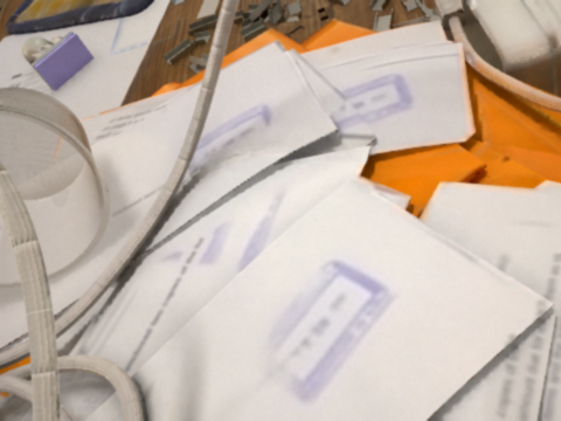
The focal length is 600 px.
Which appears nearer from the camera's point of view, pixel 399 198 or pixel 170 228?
pixel 399 198

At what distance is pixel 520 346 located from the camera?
6.37 inches

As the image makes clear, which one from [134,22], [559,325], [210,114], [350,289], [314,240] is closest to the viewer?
[559,325]

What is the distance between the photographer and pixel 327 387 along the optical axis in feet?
0.560

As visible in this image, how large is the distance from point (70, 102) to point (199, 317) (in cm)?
35.2

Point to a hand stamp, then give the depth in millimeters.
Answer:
(64, 63), 524 millimeters

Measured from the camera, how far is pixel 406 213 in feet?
0.675

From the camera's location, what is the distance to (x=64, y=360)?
0.210 meters

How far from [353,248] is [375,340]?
0.037 meters

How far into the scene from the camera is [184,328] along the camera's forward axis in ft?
0.685

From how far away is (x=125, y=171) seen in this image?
11.40 inches

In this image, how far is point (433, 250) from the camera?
0.190 meters

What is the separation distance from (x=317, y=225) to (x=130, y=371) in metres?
0.084

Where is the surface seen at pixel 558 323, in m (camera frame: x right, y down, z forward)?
(0.078, 0.032, 0.165)

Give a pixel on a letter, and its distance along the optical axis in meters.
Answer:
(397, 107), 0.253 meters

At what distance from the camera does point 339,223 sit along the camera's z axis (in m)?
0.212

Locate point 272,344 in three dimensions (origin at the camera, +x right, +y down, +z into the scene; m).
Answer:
(-0.002, 0.042, 0.188)

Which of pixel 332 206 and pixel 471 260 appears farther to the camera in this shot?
pixel 332 206

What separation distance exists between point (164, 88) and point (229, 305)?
0.220 m
